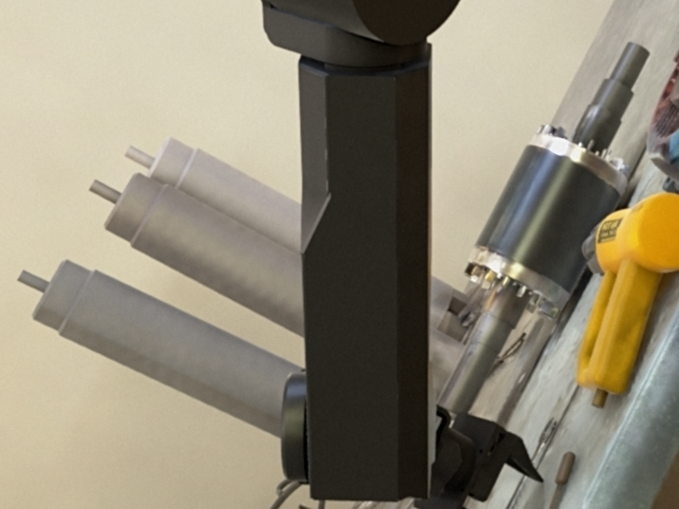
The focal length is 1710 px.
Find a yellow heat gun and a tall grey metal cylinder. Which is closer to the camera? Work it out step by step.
Yellow heat gun: at (634, 265), depth ≈ 159.8 cm
Tall grey metal cylinder: at (200, 242), depth ≈ 207.2 cm
Comparison: 159.8 < 207.2
Closer: yellow heat gun
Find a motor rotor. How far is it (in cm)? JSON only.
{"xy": [543, 236], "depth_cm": 185.6}
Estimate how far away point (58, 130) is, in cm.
245.7
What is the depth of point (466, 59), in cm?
260.8
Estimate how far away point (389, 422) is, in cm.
119.7
